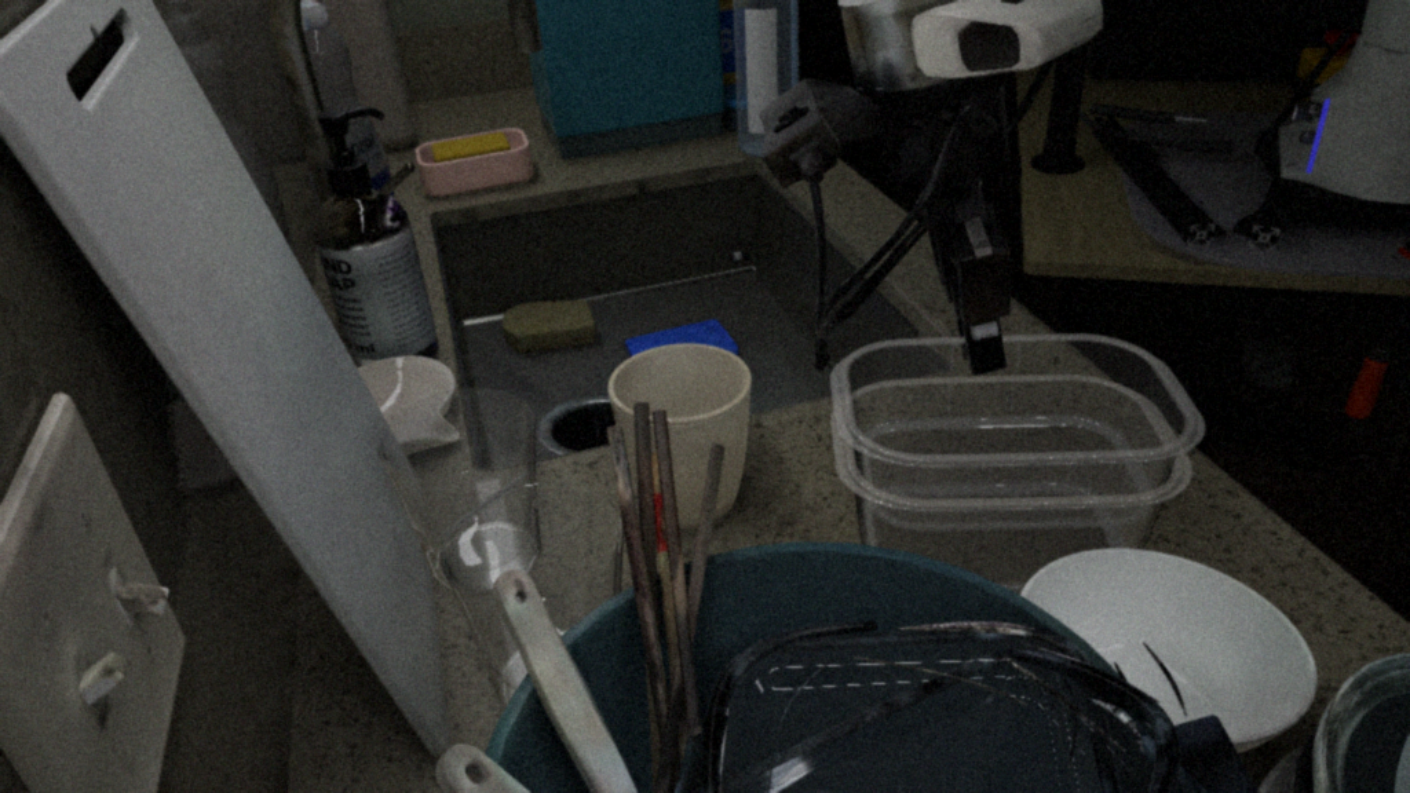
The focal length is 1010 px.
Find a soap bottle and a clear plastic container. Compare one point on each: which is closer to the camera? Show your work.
Soap bottle: pixel (395, 322), depth ≈ 82.1 cm
Clear plastic container: pixel (939, 430), depth ≈ 64.3 cm
Comparison: 64.3 < 82.1
Closer to the camera: clear plastic container
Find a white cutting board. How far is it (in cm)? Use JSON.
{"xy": [130, 201], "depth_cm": 38.0}
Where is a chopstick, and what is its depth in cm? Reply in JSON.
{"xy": [656, 683], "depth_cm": 43.6}
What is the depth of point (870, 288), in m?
0.667
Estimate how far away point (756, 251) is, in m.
1.303
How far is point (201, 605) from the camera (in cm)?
43.6
